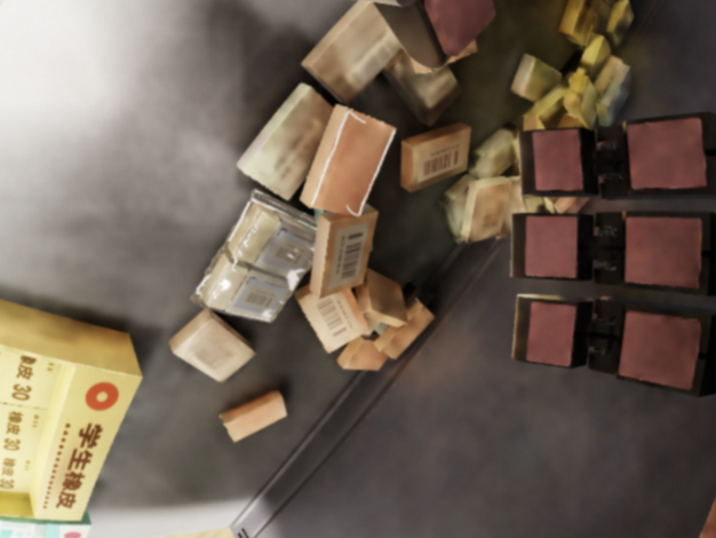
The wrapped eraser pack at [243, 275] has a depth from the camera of 0.168 meters.
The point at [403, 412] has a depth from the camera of 0.279 meters.
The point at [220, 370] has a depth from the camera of 0.198 meters.
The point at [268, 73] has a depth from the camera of 0.137 meters.
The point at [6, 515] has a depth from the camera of 0.129 meters.
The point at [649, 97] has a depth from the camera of 0.224 meters.
